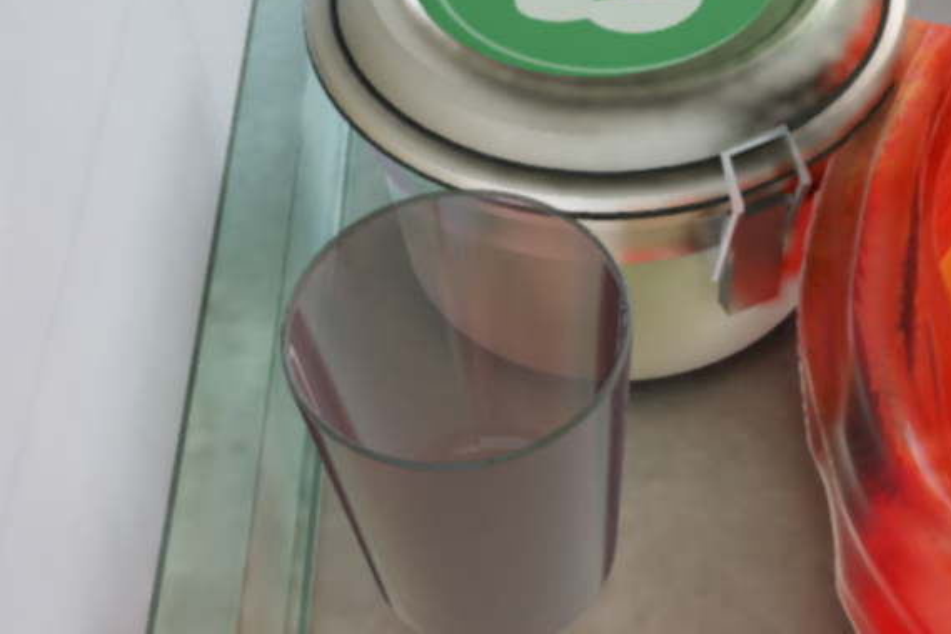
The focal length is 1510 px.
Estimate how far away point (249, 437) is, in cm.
32.0
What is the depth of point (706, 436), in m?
0.366
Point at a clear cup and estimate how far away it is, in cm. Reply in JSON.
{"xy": [472, 366], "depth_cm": 34.0}
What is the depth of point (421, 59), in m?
0.314
